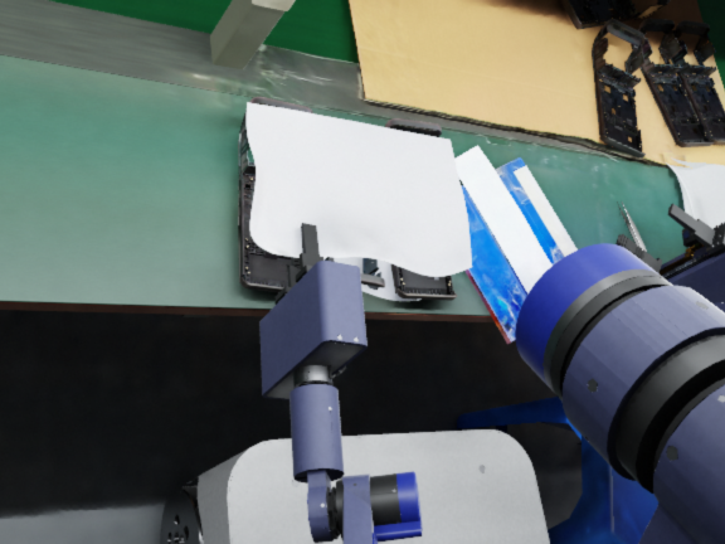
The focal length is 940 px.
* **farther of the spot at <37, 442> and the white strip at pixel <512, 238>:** spot at <37, 442>
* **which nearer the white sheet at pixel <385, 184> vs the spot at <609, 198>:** white sheet at pixel <385, 184>
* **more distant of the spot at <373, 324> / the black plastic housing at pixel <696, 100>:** spot at <373, 324>
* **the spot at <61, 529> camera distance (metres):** 1.47
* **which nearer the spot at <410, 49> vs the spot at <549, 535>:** spot at <410, 49>
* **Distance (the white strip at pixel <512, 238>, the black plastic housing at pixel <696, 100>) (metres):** 0.55
